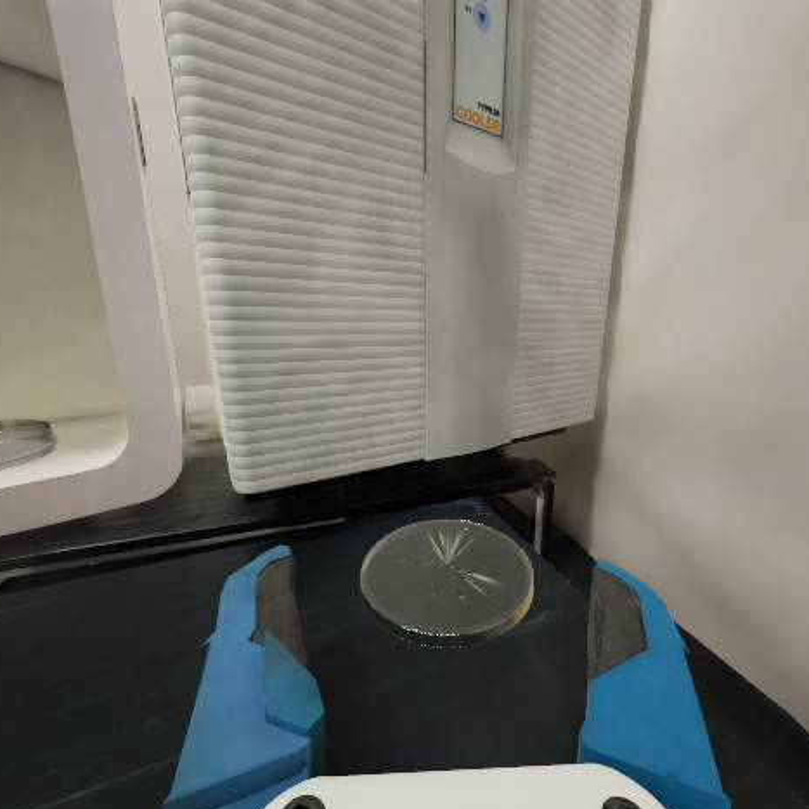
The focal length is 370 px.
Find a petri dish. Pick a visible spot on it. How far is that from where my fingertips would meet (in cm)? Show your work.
Where the fingertips would meet: pixel (447, 572), depth: about 15.9 cm
Petri dish: pixel (466, 588), depth: about 19.4 cm
Ahead = object depth - fingertip depth = 19.4 - 15.9 = 3.5 cm
Right of the fingertips: about 1.0 cm
Down from the fingertips: about 2.4 cm
Straight-line distance = sqrt(ahead^2 + right^2 + down^2) = sqrt(3.5^2 + 1.0^2 + 2.4^2) = 4.4 cm
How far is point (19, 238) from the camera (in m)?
0.336
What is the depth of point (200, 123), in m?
0.170
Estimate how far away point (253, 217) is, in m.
0.188
